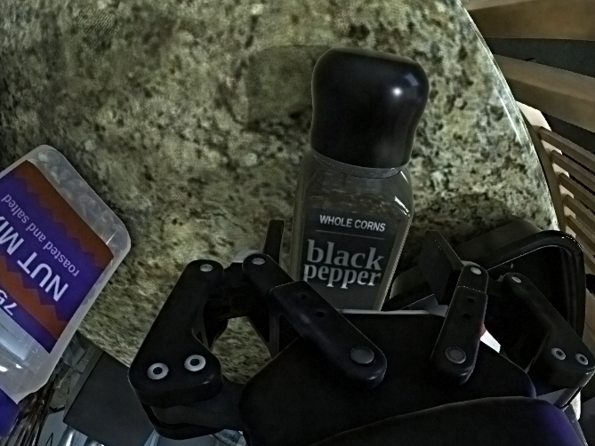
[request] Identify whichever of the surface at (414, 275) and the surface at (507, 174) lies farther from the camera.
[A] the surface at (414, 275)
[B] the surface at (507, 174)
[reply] A
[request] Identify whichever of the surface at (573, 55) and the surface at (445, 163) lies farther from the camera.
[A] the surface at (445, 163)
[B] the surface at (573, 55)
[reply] B
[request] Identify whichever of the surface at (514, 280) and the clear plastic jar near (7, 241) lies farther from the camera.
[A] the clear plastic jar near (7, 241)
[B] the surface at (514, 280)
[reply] A
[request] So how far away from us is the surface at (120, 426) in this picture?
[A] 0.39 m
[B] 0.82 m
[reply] A
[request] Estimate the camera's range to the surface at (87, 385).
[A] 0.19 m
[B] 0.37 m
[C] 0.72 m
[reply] B
